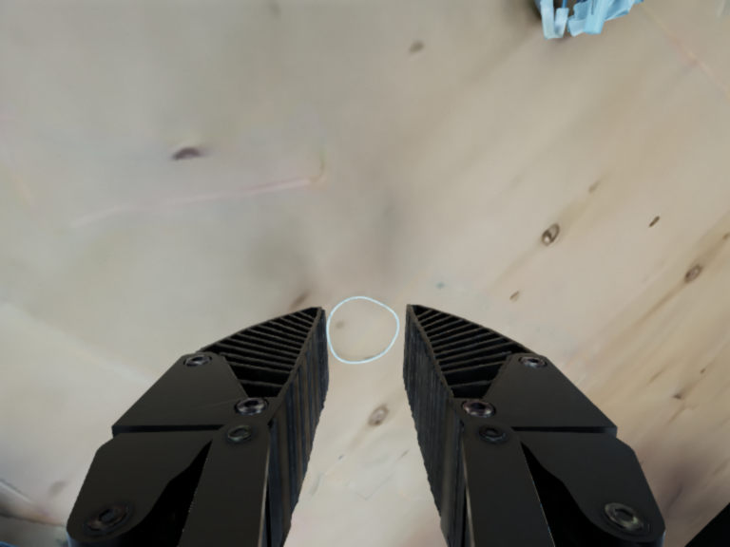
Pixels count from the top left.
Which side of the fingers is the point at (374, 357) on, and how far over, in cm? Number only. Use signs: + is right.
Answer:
+0.4
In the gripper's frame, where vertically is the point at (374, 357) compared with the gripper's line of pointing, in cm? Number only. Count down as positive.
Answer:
+2.1
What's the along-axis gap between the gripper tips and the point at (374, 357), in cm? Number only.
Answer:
3.7
